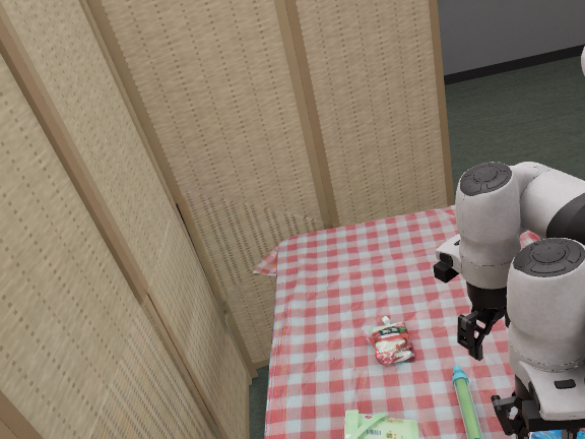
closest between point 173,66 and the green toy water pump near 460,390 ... the green toy water pump near 460,390
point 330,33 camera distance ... 5 ft
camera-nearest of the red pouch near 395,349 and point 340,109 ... the red pouch near 395,349
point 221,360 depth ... 6 ft
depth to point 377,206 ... 6 ft
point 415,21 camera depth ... 6 ft
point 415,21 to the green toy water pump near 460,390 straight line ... 4 ft
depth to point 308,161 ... 6 ft
